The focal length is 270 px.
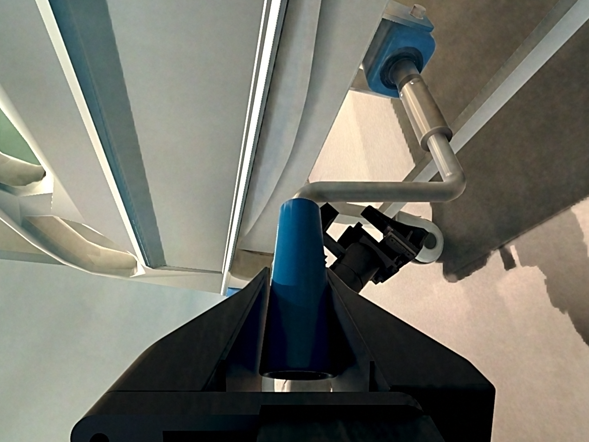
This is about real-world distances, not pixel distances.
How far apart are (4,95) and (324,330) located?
0.280 m

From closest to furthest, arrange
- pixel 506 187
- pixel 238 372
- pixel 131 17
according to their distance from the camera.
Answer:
pixel 238 372 < pixel 131 17 < pixel 506 187

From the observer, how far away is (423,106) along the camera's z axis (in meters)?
0.185

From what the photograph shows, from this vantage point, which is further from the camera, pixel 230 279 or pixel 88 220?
pixel 230 279

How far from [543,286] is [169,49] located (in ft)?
2.078

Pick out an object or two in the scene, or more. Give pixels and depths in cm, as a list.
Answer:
- bed crank [307,302]: 9.5 cm

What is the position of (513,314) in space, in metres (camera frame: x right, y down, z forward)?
(0.414, 0.177, 0.509)

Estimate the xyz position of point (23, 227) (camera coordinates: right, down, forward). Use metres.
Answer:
(-0.341, 0.009, 0.343)

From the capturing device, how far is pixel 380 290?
946 millimetres

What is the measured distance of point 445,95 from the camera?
0.775 m

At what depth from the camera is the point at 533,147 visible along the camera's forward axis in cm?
52.0

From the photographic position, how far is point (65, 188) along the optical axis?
0.924 feet

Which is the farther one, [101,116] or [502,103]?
[502,103]

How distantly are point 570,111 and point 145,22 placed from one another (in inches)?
25.66

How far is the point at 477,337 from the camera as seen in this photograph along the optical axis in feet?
1.876

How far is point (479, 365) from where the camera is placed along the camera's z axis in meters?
0.559

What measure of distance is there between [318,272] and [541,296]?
56.8 centimetres

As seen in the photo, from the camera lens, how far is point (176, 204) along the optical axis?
12.18 inches
